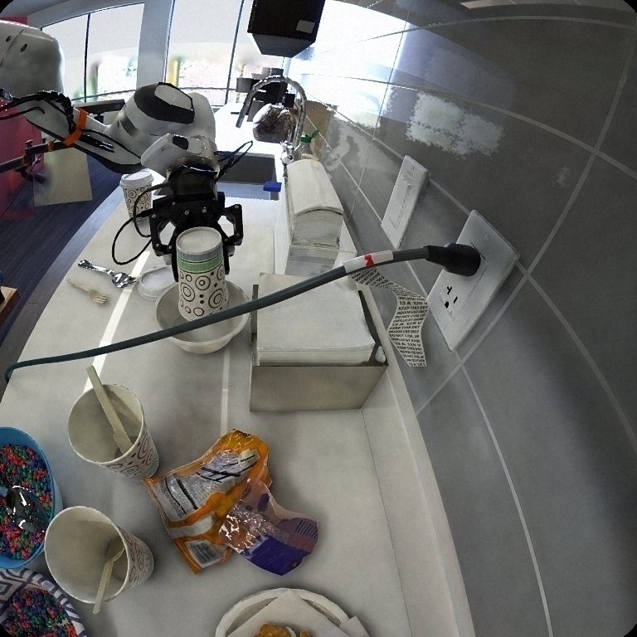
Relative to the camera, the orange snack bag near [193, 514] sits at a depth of 24 centimeters.
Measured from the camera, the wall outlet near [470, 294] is 24 centimeters away.
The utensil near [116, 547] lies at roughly 22 centimeters from the camera.
